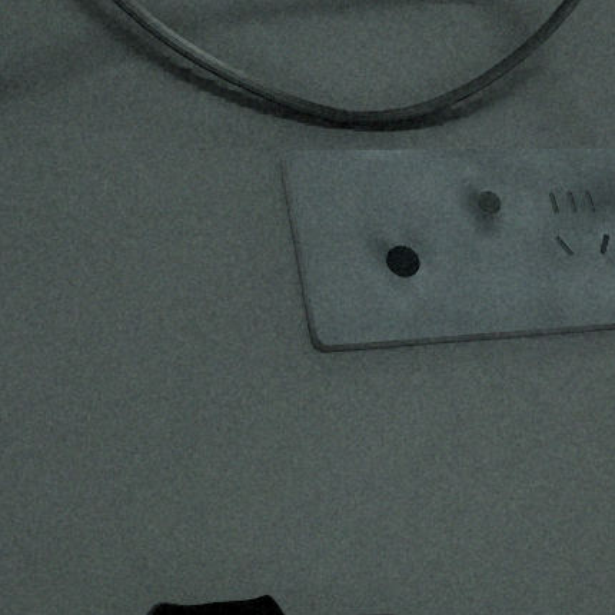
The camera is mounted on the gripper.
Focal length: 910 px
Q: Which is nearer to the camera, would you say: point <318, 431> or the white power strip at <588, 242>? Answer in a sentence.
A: The nearer one is point <318, 431>.
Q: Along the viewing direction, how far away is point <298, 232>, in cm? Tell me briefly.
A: Depth: 24.5 cm.
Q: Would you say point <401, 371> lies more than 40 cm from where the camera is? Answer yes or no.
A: no
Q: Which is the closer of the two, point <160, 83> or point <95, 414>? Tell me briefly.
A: Closer: point <95, 414>
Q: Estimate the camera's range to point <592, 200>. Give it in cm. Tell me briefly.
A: Somewhere near 27.6 cm.
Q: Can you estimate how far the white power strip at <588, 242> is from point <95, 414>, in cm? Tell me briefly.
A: Around 15.0 cm.
